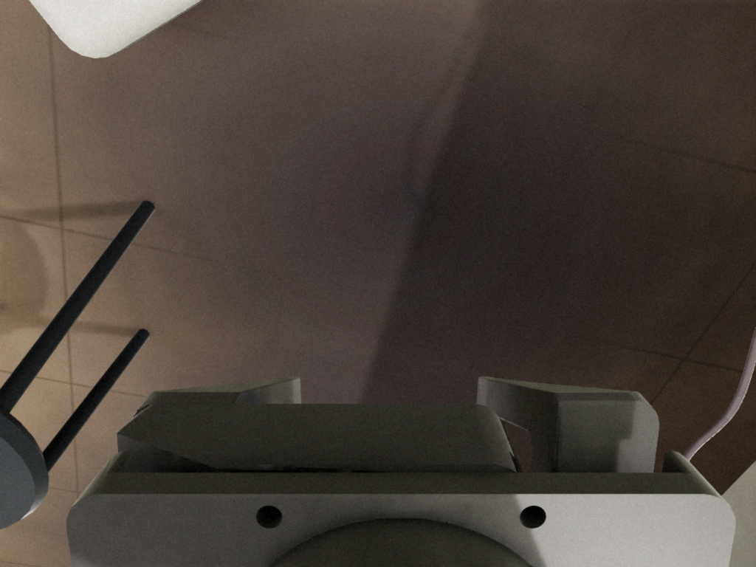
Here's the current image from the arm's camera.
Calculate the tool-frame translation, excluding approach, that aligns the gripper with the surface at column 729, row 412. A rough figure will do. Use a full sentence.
To center the surface at column 729, row 412 on the tool axis, the gripper moves 22 centimetres to the right and 10 centimetres down.
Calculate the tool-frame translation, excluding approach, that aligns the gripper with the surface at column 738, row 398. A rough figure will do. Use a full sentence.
To center the surface at column 738, row 398 on the tool axis, the gripper moves 22 centimetres to the right and 8 centimetres down.
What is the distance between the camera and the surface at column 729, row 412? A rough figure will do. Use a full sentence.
From where the picture was taken, the surface at column 729, row 412 is about 40 centimetres away.
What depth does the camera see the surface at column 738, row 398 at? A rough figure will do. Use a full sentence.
Relative to the camera, the surface at column 738, row 398 sits at a depth of 39 centimetres.
